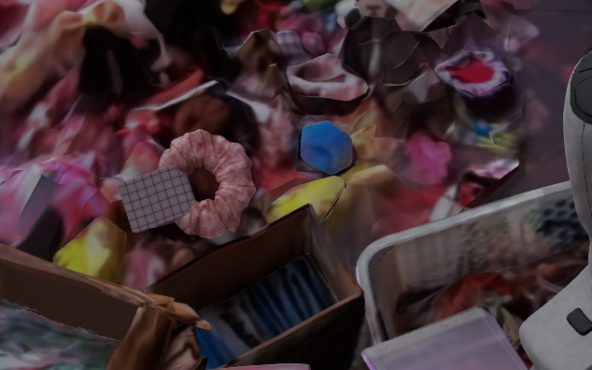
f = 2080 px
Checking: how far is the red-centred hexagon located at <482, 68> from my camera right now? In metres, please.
1.69
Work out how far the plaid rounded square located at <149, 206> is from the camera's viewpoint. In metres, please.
1.61
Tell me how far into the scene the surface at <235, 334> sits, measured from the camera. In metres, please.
1.49
